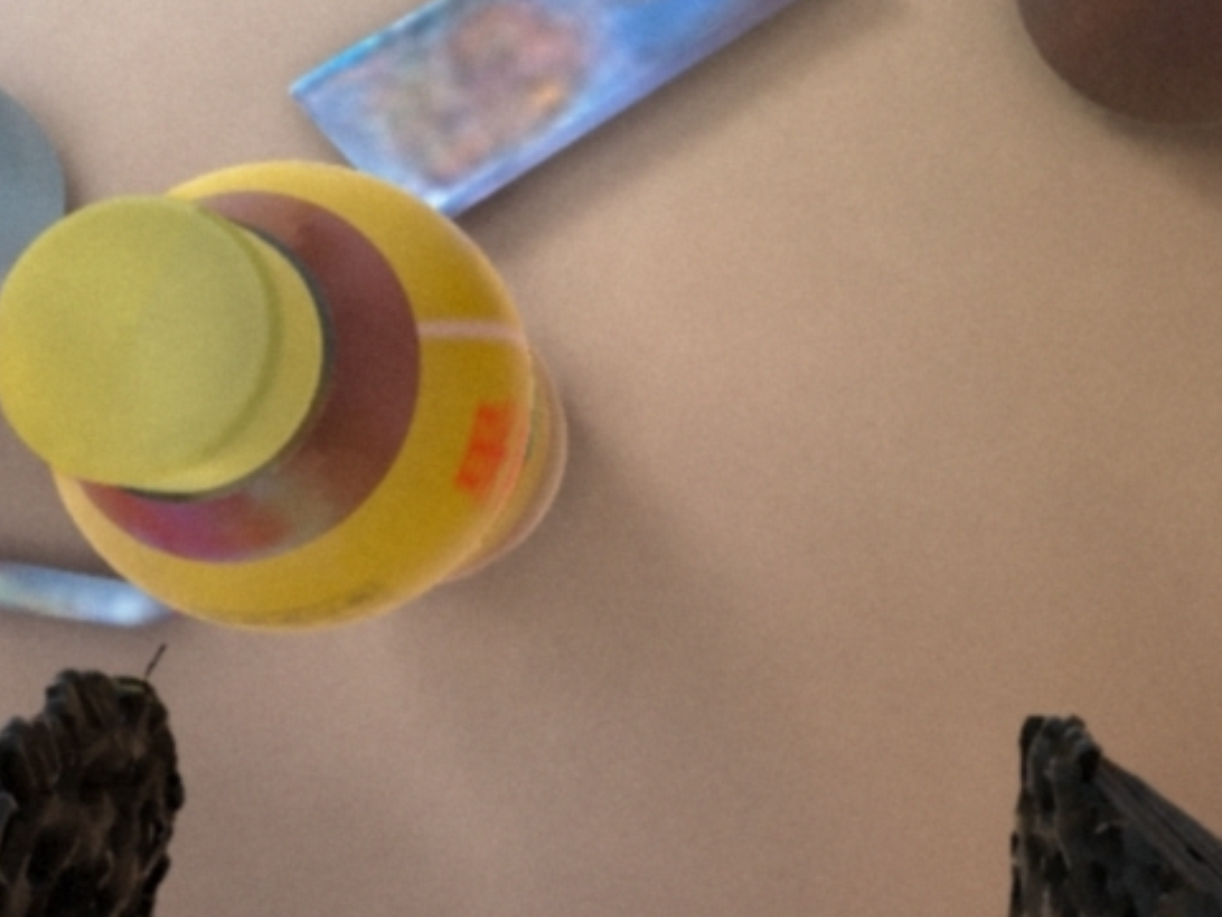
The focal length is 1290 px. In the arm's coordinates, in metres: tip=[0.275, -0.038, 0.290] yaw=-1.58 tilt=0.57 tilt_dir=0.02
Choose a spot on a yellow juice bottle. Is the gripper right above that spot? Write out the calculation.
Yellow juice bottle: pixel (440, 443)
Where the gripper would land: (627, 587)
Offset right in the picture: about -0.023 m
Offset up in the picture: about 0.026 m
Picture right, in the arm's axes = (cos(yaw), sin(yaw)) = (cos(-1.58), sin(-1.58)) = (-0.009, -1.000)
Picture up, in the arm's axes = (-sin(yaw), cos(yaw)) = (1.000, -0.009)
Move = offset right * picture right + offset up * picture up = -0.023 * (-0.009, -1.000) + 0.026 * (1.000, -0.009) = (0.026, 0.023) m
New position = tip + move = (0.275, -0.038) + (0.026, 0.023) = (0.301, -0.015) m
Distance to move = sqrt(0.026^2 + 0.023^2) = 0.035 m
Lined up (within 0.02 m)? 0.035 >= 0.02, so no
